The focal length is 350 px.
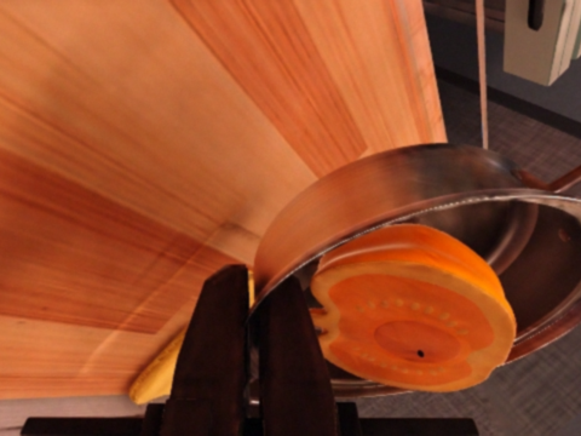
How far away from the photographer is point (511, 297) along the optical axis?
12.3cm

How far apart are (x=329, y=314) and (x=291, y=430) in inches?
1.31

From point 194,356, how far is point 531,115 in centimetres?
41.9

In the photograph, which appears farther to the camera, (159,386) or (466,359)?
(159,386)

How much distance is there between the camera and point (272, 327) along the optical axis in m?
0.08

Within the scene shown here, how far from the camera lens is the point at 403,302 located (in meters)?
0.08

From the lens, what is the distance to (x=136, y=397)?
0.19 metres

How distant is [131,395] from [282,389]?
162mm

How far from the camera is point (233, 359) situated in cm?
7.7

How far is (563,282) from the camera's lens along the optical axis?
105 mm

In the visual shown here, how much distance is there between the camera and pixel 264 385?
0.07 m

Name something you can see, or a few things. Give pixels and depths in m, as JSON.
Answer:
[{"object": "orange pumpkin", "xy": [433, 320], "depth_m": 0.083}]

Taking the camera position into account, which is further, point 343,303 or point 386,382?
point 386,382

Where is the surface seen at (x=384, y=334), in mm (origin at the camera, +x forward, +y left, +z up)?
(94, -25, -31)

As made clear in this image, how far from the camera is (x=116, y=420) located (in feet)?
0.24

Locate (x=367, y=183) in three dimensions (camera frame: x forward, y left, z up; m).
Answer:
(0.078, -0.017, 0.008)

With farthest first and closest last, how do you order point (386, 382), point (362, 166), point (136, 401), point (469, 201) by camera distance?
point (136, 401)
point (386, 382)
point (362, 166)
point (469, 201)

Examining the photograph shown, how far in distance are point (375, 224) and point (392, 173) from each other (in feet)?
0.06
